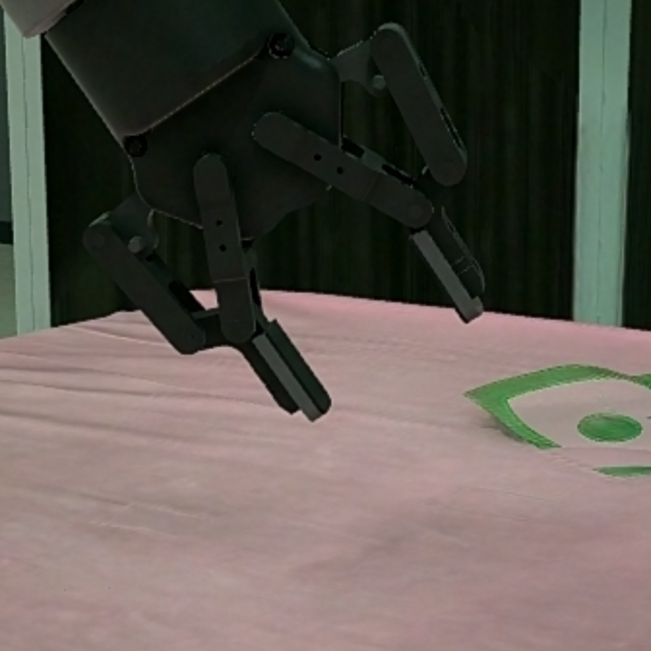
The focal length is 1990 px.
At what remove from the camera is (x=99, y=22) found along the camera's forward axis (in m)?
0.674

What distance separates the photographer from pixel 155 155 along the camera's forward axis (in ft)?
2.322

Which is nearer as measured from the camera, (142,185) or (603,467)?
(142,185)

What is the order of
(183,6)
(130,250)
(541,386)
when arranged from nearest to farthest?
(183,6) < (130,250) < (541,386)

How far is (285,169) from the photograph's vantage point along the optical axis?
70.4 cm

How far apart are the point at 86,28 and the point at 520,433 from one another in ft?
1.194

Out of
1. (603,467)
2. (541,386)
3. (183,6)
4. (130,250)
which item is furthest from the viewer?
(541,386)

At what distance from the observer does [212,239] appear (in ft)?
2.318

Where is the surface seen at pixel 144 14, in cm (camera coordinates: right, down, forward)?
(-6.1, -10.4, 67.0)

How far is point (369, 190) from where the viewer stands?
0.700m

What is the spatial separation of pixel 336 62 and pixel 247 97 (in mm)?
34

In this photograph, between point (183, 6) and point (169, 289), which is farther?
point (169, 289)

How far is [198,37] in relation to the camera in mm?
673

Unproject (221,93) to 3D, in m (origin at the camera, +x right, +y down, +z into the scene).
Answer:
(-0.036, -0.081, 0.700)

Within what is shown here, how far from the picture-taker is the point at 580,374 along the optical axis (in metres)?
1.012

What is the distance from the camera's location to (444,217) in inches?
28.04

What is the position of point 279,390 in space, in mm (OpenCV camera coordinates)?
(-17, 24, 727)

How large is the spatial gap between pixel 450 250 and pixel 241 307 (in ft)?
0.255

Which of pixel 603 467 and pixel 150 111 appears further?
pixel 603 467

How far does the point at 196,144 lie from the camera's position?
70.5 centimetres

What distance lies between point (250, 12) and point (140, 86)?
0.045m

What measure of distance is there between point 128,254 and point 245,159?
0.179 feet

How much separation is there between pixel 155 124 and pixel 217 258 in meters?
0.052
